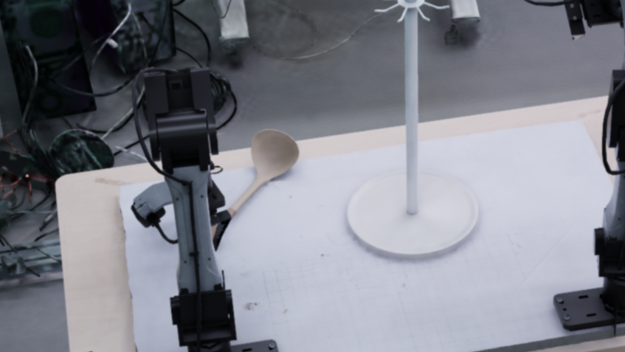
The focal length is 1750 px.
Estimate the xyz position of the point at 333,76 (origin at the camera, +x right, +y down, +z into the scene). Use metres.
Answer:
(0.050, -0.239, 4.200)

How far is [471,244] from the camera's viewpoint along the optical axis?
274.4 cm

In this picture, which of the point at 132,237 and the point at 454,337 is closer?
the point at 454,337

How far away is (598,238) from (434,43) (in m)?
1.79

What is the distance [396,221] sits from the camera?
9.112ft

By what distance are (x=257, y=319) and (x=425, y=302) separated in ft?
0.83

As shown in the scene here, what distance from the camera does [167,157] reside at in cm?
236.4

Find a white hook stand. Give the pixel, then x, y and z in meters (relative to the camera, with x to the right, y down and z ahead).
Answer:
(432,203), at (0.193, 0.044, 2.808)

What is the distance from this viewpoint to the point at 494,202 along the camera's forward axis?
2820 millimetres

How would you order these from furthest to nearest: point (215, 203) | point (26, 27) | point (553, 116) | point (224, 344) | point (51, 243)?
point (26, 27)
point (51, 243)
point (553, 116)
point (215, 203)
point (224, 344)

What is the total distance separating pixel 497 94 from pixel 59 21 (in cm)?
103.1

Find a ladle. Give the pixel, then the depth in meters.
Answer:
(272, 154), 2.925 meters

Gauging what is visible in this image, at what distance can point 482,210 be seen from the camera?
280.6cm

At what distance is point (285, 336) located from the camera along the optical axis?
102.66 inches

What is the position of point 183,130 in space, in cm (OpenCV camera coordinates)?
(-17.4, -6.2, 235.6)

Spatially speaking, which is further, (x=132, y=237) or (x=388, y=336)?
(x=132, y=237)

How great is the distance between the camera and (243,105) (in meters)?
4.13

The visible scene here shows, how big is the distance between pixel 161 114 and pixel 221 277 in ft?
0.81

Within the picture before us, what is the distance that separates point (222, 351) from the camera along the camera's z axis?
2497 mm
